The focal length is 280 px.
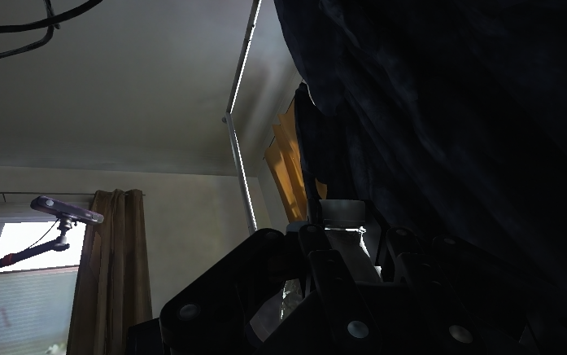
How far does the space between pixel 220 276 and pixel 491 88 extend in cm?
22.5

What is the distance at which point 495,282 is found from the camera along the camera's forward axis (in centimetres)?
9.9

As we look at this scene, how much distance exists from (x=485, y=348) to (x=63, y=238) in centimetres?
89.5

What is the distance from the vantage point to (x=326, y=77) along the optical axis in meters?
0.484

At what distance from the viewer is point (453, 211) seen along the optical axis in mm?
211

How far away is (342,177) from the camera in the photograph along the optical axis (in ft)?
1.143

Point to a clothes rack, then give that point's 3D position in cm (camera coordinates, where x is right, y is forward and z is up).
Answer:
[251,230], at (-8.9, 78.7, -15.0)

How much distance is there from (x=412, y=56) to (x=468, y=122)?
0.310 feet

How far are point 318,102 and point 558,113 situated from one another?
432 millimetres

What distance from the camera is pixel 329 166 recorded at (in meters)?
0.364

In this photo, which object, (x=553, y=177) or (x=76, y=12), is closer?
(x=553, y=177)

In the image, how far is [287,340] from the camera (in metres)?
0.073

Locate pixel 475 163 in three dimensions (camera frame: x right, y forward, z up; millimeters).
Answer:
(129, 183, 10)

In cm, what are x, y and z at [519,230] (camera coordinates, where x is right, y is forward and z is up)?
(14.0, 16.3, -3.1)

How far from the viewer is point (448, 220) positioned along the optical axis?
0.219 m

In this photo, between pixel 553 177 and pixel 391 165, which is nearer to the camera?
pixel 553 177

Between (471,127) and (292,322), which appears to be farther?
(471,127)

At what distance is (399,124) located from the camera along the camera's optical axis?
283 mm
